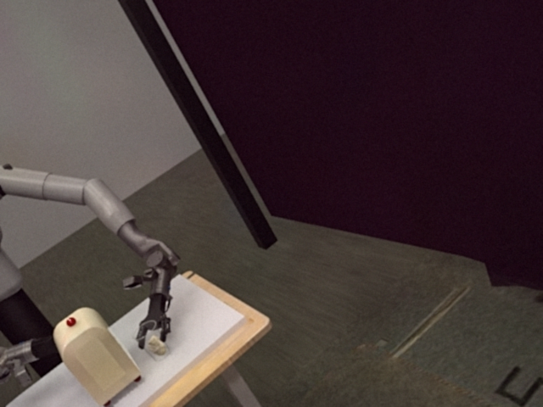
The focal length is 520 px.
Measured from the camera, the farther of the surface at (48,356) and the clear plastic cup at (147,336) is the surface at (48,356).
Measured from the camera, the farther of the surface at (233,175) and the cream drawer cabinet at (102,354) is the surface at (233,175).
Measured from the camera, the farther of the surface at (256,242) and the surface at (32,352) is the surface at (256,242).
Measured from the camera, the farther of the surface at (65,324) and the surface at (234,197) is the surface at (234,197).
